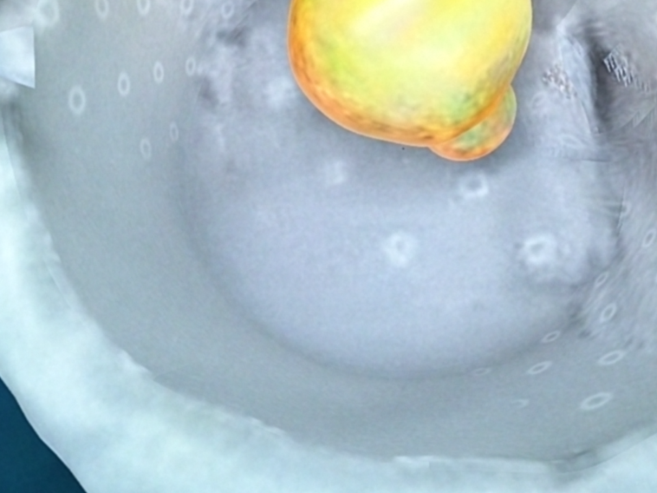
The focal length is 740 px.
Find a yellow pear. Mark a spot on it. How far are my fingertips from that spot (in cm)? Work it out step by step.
Where the fingertips would meet: pixel (350, 340), depth ~ 9.1 cm
Yellow pear: pixel (438, 80), depth ~ 20.2 cm
Ahead = object depth - fingertip depth = 20.2 - 9.1 = 11.1 cm
Right of the fingertips ~ 2.0 cm
Down from the fingertips ~ -4.6 cm
Straight-line distance = sqrt(ahead**2 + right**2 + down**2) = sqrt(11.1**2 + 2.0**2 + (-4.6)**2) = 12.2 cm
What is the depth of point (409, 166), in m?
0.256
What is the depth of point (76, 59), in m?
0.178
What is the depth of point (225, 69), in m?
0.264
